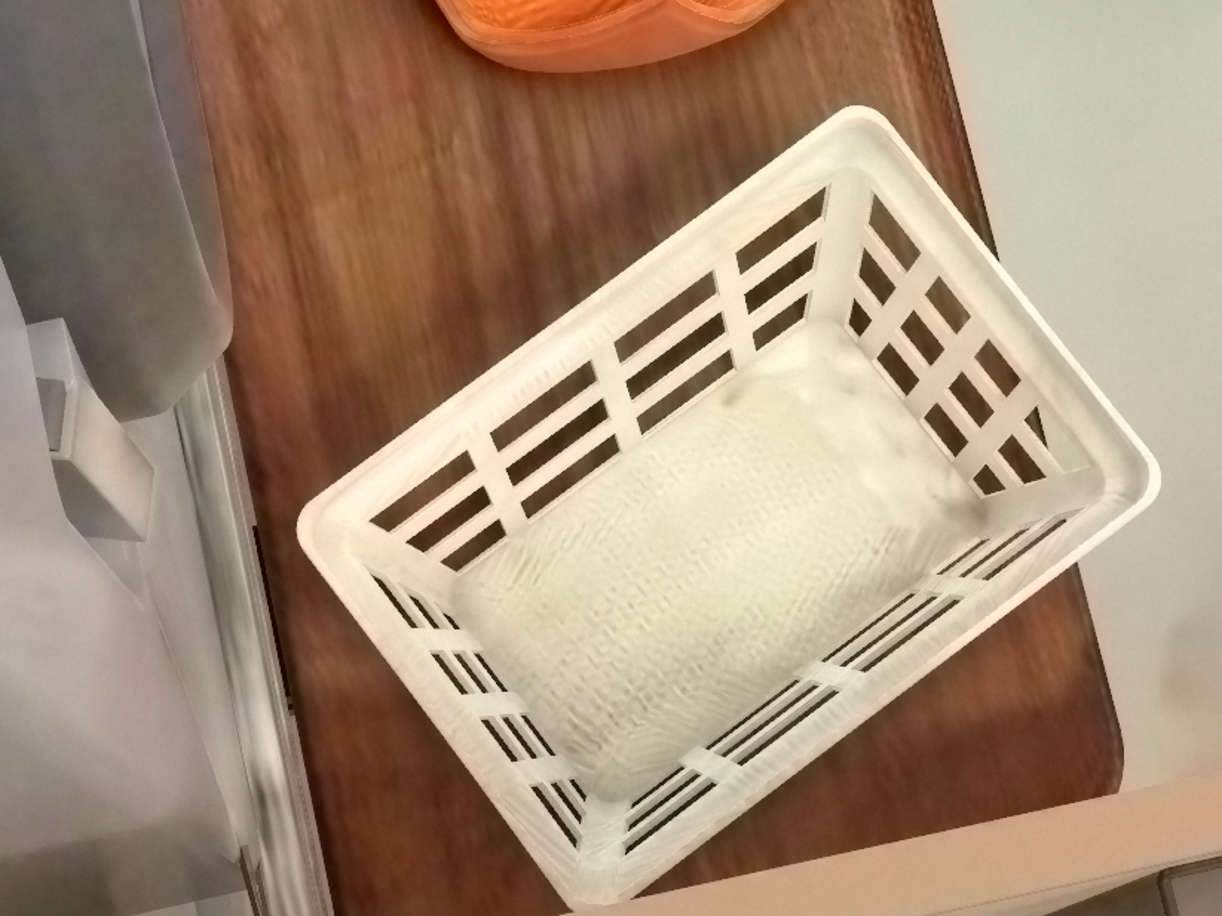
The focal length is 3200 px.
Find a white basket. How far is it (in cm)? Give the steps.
Pixel: (659, 621)
Edge pixels: (435, 725), (1019, 288)
Size in pixels = √((1019 - 435)² + (725 - 288)²) = 729 px
Real size ≈ 14.7 cm
Depth = focal length · real size / size in pixels = 3200 · 14.7 / 729 = 64.5 cm
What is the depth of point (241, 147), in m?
0.712
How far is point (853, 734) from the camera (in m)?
0.684
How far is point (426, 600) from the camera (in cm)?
67.0
